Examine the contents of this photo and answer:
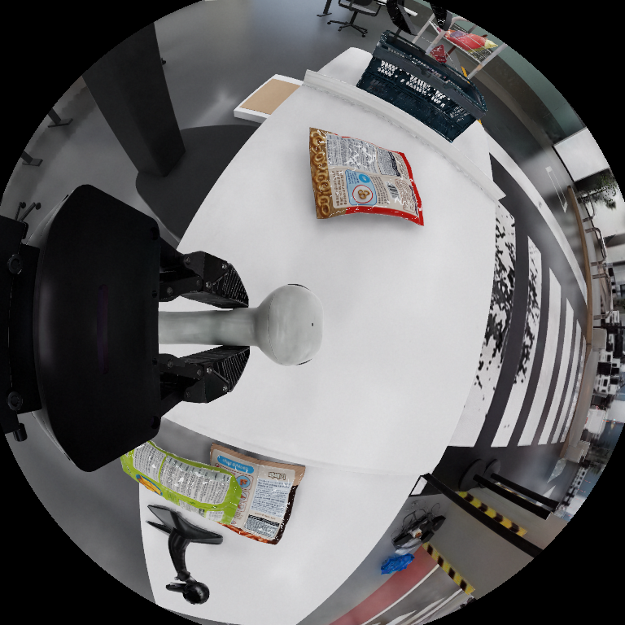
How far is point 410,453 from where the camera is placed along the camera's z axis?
347 millimetres

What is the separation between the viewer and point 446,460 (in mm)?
1248

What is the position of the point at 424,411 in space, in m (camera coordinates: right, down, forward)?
(0.204, 0.181, 0.356)

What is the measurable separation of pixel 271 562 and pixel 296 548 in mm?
95

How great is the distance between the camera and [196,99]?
996 millimetres

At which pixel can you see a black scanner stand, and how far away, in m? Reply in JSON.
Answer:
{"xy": [175, 528], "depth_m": 0.255}

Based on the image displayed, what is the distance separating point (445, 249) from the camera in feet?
1.27

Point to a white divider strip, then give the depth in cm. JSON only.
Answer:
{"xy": [421, 135], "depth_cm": 38.9}

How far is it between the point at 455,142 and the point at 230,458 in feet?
3.03

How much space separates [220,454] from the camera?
303 millimetres

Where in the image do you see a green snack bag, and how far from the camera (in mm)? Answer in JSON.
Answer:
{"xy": [167, 479], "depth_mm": 219}

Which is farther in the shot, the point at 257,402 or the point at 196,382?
the point at 257,402

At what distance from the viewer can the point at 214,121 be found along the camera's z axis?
102.4cm

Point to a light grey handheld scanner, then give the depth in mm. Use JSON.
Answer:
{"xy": [285, 342], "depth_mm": 147}

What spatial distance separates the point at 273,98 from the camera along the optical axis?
1.04m

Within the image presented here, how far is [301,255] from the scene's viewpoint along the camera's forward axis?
1.063 ft

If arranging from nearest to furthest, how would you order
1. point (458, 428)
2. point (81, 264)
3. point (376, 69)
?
point (81, 264), point (376, 69), point (458, 428)

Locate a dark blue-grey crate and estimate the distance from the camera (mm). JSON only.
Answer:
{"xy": [428, 117], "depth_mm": 377}

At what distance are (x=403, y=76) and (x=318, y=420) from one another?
0.73 meters

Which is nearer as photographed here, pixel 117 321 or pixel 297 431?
pixel 117 321

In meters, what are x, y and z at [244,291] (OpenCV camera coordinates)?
(-0.056, -0.017, 0.183)

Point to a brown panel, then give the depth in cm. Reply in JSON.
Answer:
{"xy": [251, 114], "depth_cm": 101.5}

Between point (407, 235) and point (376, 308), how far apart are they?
149 millimetres
